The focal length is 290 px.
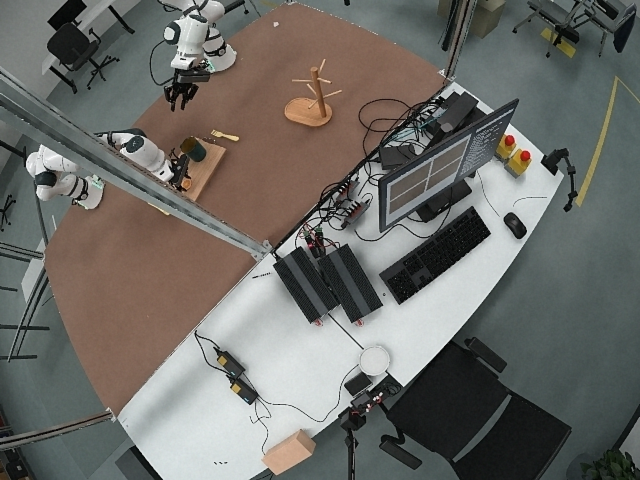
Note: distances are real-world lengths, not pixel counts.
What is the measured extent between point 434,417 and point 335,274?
0.843 m

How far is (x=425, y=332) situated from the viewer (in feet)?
2.989

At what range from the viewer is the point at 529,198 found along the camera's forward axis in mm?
947

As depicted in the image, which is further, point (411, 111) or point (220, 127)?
point (220, 127)

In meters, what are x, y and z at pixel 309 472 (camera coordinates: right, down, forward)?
(-0.070, 1.550, 1.460)

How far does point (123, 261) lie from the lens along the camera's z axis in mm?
1144

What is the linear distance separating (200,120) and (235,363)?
1.124 m

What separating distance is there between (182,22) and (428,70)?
1.078 meters

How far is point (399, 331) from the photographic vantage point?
3.039 ft

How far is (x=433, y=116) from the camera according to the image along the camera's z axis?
3.365 feet

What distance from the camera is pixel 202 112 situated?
4.125 feet

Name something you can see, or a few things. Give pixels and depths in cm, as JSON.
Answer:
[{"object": "black cables", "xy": [334, 208], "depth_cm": 102.3}, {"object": "monitor", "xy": [427, 172], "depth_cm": 69.6}, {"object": "light brown box", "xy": [286, 448], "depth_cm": 80.1}, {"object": "wooden mug tree", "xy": [313, 109], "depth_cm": 114.2}, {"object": "keyboard", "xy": [456, 235], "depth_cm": 94.5}, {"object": "power supply", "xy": [301, 271], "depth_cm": 96.1}]

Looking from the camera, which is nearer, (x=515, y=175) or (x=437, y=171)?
(x=437, y=171)

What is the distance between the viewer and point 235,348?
994mm

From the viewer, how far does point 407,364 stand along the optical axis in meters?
0.896

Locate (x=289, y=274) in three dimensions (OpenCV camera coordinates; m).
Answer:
(-0.104, 0.117, 0.963)

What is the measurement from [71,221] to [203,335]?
3.926 ft

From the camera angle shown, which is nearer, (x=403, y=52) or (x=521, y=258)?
(x=403, y=52)
